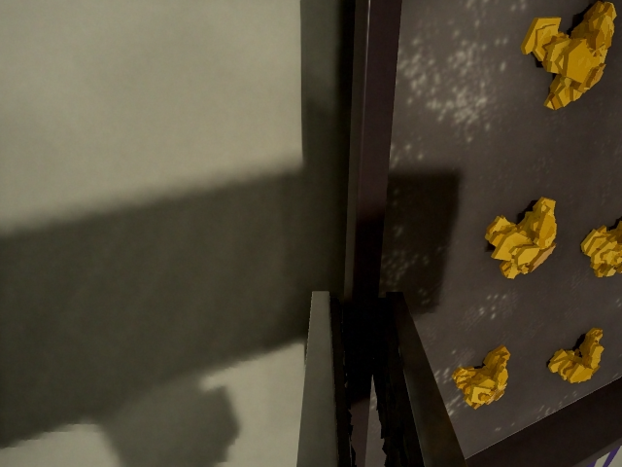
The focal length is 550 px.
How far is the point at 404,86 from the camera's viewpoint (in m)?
0.12

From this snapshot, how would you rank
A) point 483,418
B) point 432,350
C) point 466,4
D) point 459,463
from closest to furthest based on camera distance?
1. point 459,463
2. point 466,4
3. point 432,350
4. point 483,418

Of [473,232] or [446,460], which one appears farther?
[473,232]

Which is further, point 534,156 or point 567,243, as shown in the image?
point 567,243

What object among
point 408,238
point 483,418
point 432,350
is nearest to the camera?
point 408,238

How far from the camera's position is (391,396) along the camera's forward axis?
0.10 metres

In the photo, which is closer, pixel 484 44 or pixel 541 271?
pixel 484 44

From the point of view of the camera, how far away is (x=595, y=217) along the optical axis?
187 millimetres

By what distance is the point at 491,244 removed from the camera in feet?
0.54

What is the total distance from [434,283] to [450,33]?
0.07 metres

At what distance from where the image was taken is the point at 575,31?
0.452ft

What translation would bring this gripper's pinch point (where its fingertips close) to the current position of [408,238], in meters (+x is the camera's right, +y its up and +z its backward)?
(0.015, 0.023, -0.011)

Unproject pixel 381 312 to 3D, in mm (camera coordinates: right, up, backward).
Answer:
(16, -18, -124)

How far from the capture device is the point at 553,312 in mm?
203

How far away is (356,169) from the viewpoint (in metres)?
0.10

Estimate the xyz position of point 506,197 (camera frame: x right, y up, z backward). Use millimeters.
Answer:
(57, 10, -159)

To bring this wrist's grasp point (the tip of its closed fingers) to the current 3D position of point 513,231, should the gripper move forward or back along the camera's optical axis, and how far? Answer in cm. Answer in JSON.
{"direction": "forward", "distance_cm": 2.4}

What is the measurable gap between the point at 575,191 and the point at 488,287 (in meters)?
0.04

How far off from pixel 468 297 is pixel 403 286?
30 millimetres

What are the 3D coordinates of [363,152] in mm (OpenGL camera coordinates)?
(10, 15, -101)

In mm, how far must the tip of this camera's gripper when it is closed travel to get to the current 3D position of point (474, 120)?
61

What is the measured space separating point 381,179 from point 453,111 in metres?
0.04

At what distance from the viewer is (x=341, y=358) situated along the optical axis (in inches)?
4.34

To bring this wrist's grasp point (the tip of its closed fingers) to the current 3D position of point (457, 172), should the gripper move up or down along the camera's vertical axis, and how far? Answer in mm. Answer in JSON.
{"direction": "up", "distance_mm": 41}

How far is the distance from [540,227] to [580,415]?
0.439ft

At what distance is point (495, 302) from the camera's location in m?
0.18

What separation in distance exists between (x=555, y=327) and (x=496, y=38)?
0.408 ft
